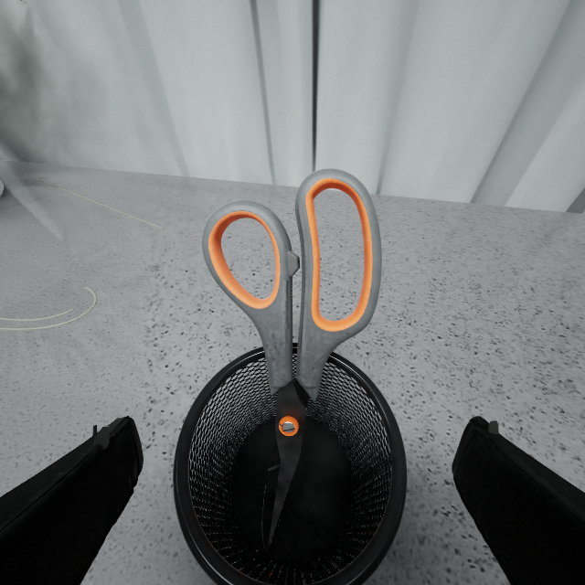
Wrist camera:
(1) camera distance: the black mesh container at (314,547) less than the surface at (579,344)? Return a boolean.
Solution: true
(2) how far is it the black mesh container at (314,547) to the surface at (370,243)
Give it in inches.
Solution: I get 6.8 inches.
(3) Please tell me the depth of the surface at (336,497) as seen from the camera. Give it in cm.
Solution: I'd estimate 16.9 centimeters.
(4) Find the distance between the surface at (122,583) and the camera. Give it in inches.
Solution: Roughly 5.8 inches from the viewpoint.
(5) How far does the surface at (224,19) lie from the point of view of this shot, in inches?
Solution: About 13.9 inches from the camera.
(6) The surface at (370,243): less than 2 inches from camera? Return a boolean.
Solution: false
